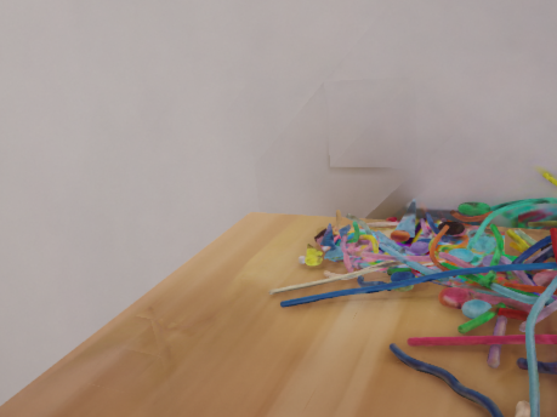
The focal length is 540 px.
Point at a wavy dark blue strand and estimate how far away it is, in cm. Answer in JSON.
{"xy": [443, 372], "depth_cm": 39.8}
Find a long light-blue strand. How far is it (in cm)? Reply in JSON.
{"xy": [530, 347], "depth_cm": 38.6}
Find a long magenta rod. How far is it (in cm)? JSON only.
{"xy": [450, 341], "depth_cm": 43.3}
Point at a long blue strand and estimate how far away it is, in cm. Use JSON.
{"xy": [516, 266], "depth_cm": 49.4}
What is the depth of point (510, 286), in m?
0.48
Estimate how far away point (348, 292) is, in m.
0.52
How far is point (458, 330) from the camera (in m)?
0.45
